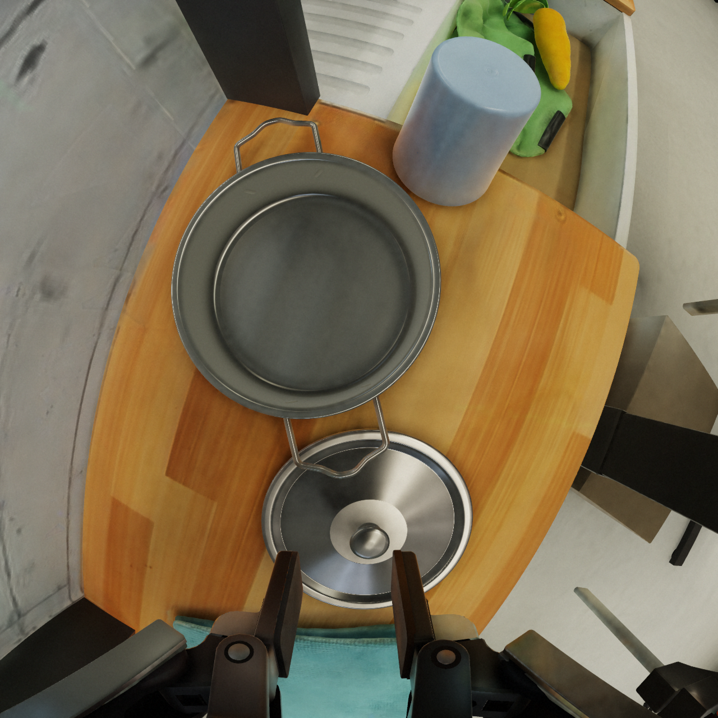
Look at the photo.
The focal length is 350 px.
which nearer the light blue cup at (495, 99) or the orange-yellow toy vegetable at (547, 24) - The light blue cup
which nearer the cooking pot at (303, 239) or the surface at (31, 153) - The surface at (31, 153)
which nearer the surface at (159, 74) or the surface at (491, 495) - The surface at (159, 74)
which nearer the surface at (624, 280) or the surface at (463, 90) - The surface at (463, 90)
